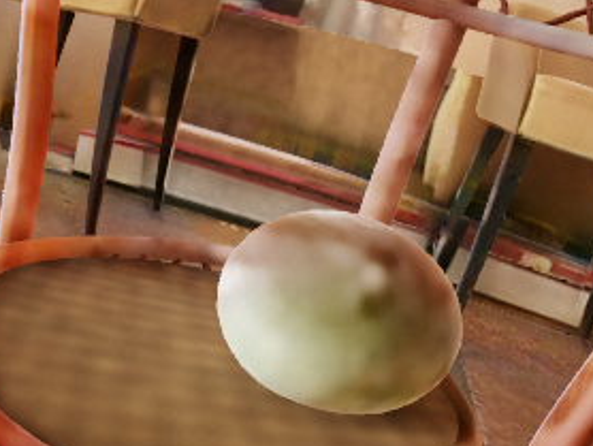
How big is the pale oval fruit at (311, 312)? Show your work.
Physical size ~ 10.6 cm
Opposite edges: (218, 312), (460, 312)
Apparent size = 460 - 218 = 242 px
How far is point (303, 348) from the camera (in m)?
0.24
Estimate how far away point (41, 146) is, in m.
0.33
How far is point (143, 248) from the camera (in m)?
0.40
